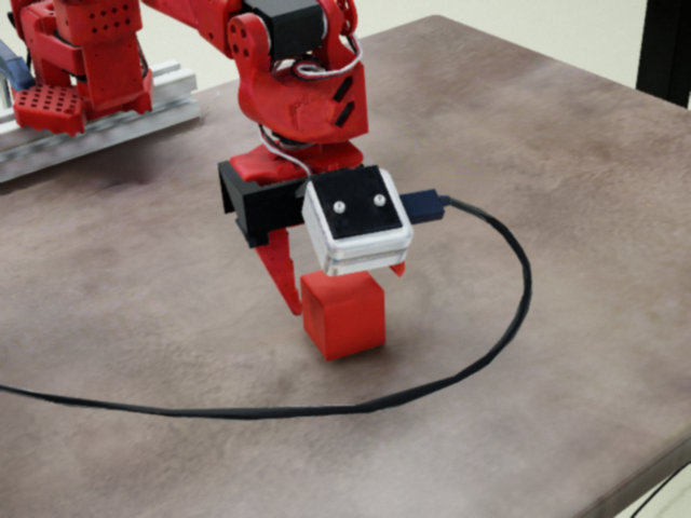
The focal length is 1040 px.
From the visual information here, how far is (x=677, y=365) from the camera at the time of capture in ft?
1.91

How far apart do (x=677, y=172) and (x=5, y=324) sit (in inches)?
19.03

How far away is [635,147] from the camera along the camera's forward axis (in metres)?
0.80

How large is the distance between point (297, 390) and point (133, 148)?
13.02 inches

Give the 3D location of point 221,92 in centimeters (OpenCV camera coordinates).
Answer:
(-10.9, -14.6, 91.2)

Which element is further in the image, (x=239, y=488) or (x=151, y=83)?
(x=151, y=83)

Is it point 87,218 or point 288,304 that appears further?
point 87,218

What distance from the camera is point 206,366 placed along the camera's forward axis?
0.59m

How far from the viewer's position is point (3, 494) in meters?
0.52

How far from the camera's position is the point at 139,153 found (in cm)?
81.9

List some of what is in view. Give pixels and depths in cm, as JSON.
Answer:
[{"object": "red cube", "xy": [338, 318], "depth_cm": 58.2}]

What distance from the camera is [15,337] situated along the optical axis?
0.62 m

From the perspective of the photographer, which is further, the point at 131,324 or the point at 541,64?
the point at 541,64

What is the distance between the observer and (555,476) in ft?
1.69

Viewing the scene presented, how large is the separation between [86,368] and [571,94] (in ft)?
1.61

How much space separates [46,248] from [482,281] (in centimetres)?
29.4

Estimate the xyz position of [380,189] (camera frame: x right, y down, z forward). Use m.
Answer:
(0.017, -0.033, 0.492)

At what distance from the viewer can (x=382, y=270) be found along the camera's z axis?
67.1 centimetres
